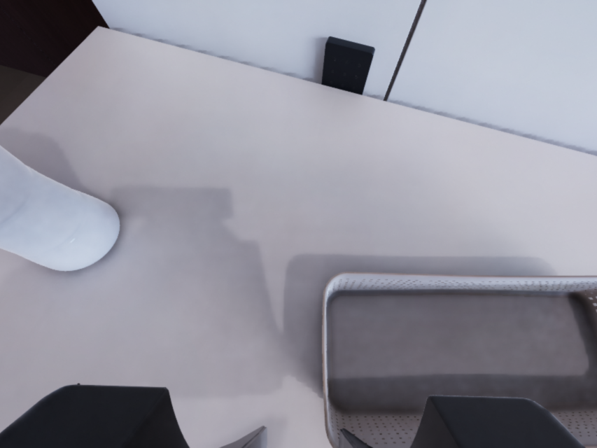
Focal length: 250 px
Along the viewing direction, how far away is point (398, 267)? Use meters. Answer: It's 0.224 m away.
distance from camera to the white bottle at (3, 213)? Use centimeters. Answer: It's about 15.4 cm away.
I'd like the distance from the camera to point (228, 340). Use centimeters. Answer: Maybe 20.3 cm.
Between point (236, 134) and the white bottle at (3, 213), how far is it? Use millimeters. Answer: Approximately 184 mm.
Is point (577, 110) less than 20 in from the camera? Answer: yes
